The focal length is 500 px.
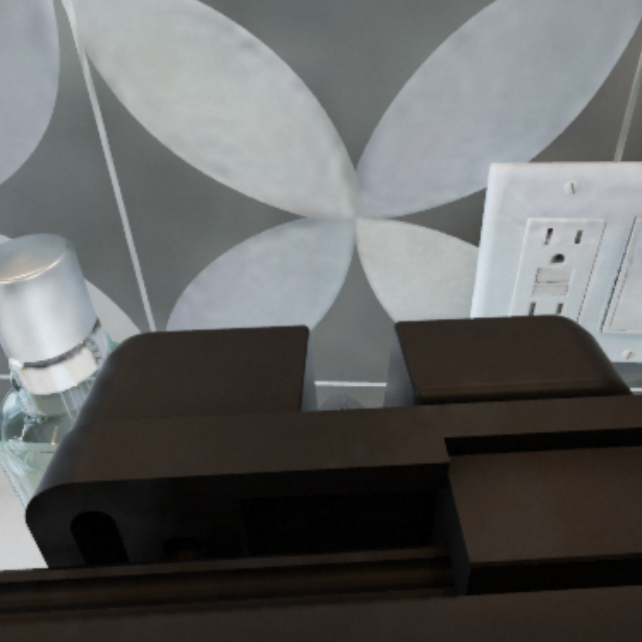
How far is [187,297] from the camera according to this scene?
0.884ft

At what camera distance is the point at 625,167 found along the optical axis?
19.8cm

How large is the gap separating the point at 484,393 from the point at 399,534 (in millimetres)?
14

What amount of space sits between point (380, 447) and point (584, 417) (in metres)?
0.02

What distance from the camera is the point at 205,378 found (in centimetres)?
4.8

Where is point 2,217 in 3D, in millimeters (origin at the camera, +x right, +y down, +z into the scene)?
(-153, -54, 243)

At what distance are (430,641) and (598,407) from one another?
0.02 metres

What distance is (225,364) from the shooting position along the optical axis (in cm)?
4.9

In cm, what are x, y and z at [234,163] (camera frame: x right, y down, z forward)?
(-3.8, -7.2, 21.3)

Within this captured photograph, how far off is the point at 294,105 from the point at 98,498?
0.596 feet

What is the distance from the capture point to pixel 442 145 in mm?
199

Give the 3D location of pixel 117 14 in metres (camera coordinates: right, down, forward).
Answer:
(-0.079, -0.118, 0.172)

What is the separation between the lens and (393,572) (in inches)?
1.70

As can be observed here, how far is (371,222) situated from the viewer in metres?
0.23

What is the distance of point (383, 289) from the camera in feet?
0.84

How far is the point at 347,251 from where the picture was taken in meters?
0.24
